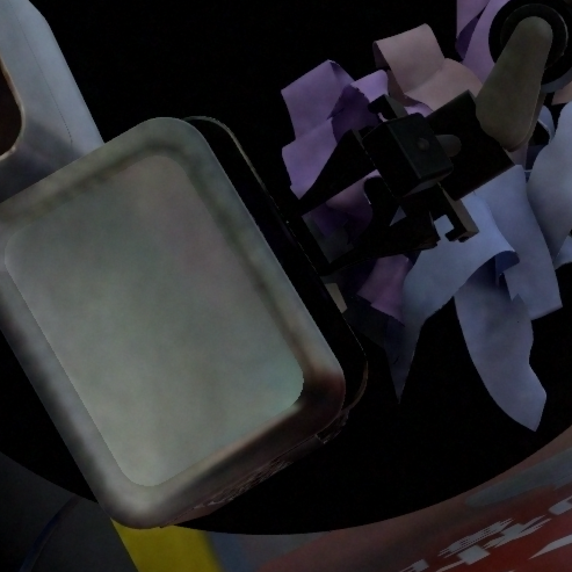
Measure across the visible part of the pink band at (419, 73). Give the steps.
Physical span ≈ 4.4 cm
Opposite edges: (402, 91), (442, 53)
Apparent span = √((442 - 402)² + (91 - 53)²) = 55 px
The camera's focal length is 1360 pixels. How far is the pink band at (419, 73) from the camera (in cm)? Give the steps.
Depth = focal length × physical span / apparent span = 1360 × 4.4 / 55 = 108.8 cm
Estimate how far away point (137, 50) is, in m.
1.15
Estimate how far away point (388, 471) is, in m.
1.11
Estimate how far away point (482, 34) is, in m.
1.10
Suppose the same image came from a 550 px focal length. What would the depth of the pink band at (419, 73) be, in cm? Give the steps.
Depth = focal length × physical span / apparent span = 550 × 4.4 / 55 = 44.0 cm
